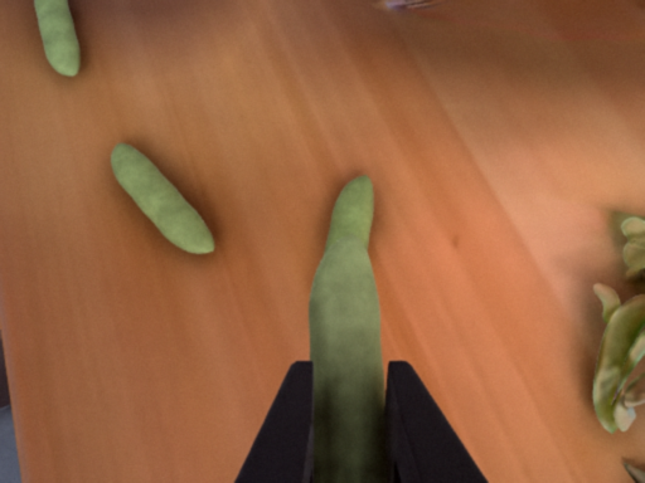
Operator: Does the surface at (339, 418) appear deeper in the image than the empty husk at pixel (611, 401)? Reply YES or NO.
Robot: NO
Operator: Looking at this photo, is the surface at (52, 14) or the surface at (383, 395) farther from where the picture was taken? Tell me briefly.
Robot: The farther one is the surface at (52, 14).
Operator: I'd like to know the distance between the empty husk at pixel (611, 401) and the surface at (52, 14). Roughly is fine. Tell me briefly.
Robot: They're about 23 centimeters apart.
Operator: What distance separates the green edamame pod at pixel (57, 29) from the camera? Roughly is fine. Tell me briefly.
Robot: 27 centimeters, roughly.
